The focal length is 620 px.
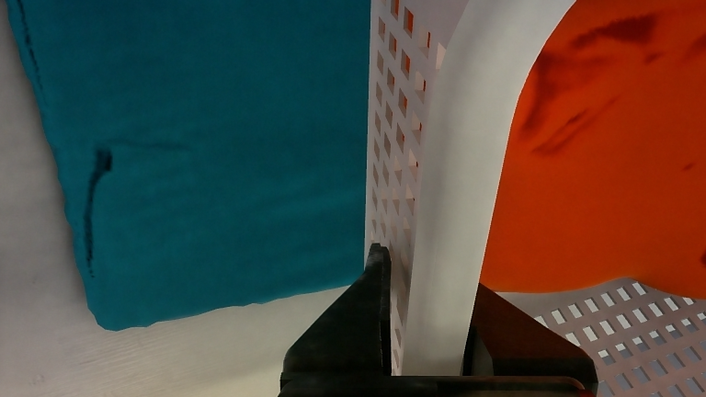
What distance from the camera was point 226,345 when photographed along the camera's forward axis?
404mm

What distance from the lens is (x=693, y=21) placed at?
0.176 m

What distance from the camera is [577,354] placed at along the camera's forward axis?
0.421 feet

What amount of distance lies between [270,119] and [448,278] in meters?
0.216

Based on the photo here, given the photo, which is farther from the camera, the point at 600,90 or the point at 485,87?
the point at 600,90

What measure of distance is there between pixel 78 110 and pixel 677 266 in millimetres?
271

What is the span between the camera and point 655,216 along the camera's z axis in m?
0.238

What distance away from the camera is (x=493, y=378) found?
12.1 centimetres

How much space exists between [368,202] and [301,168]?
0.344 feet

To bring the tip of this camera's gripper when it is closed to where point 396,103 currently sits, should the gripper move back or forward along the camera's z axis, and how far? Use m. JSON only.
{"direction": "back", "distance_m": 0.036}

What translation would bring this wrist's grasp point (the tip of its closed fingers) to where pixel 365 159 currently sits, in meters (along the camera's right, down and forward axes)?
(-0.010, -0.051, 0.142)

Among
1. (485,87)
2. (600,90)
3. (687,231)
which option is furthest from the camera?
(687,231)

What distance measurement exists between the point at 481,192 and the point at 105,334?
31.7 cm

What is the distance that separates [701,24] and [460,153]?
0.125 meters

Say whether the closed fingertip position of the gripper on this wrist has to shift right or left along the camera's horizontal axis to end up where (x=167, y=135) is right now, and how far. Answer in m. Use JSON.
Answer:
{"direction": "left", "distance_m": 0.104}

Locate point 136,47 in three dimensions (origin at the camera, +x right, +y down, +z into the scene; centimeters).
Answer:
(-9.2, -6.4, 26.3)

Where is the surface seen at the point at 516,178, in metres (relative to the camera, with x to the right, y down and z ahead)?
(0.049, -0.006, 0.187)

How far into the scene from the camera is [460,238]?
106mm

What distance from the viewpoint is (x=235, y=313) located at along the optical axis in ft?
1.283

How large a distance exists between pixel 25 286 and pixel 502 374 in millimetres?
279

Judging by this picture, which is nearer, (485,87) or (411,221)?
(485,87)

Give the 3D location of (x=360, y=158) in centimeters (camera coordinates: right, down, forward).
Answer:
(0.4, -2.2, 34.2)

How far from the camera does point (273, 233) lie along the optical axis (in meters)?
0.341

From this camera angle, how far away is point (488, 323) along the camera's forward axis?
0.144 meters

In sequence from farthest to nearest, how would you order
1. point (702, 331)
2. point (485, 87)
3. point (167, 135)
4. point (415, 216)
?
point (702, 331) > point (167, 135) > point (415, 216) > point (485, 87)

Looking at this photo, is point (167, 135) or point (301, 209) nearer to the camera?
point (167, 135)

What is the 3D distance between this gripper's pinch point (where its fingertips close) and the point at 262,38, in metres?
0.145
